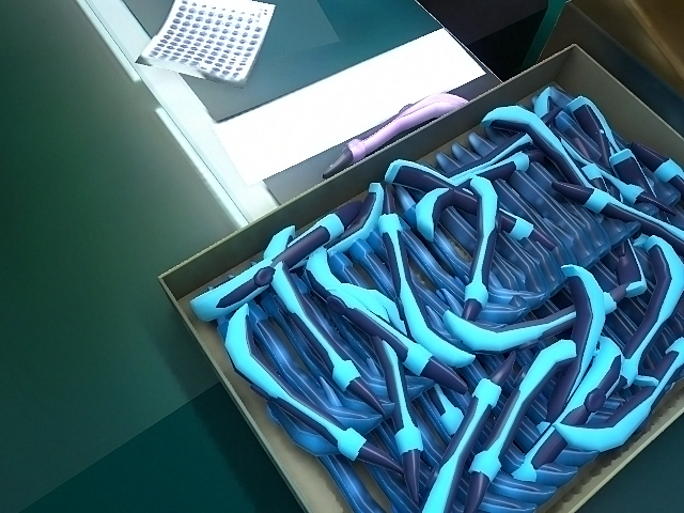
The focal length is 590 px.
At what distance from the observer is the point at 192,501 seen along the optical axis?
49.4cm

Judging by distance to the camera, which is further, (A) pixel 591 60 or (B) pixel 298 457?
(A) pixel 591 60

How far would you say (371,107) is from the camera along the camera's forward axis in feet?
2.269

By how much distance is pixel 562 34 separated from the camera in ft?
2.297

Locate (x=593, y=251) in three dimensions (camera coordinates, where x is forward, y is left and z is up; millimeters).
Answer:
(577, -246, 5)

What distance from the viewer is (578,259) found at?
585mm

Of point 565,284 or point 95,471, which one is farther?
point 565,284

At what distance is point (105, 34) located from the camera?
0.719m

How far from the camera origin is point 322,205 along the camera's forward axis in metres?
0.600

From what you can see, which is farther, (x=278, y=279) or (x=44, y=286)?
(x=44, y=286)

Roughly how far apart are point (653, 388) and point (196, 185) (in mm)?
482

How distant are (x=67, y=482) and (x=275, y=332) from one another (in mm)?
211

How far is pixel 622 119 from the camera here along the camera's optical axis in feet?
2.211

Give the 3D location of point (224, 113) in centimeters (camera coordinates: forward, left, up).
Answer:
(67.7, 13.4, 16.3)

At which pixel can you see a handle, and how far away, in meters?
[638,420], 0.499 meters

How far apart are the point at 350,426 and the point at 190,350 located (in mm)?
169

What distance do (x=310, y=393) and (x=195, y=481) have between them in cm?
12.2

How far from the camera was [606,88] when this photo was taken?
2.202 feet
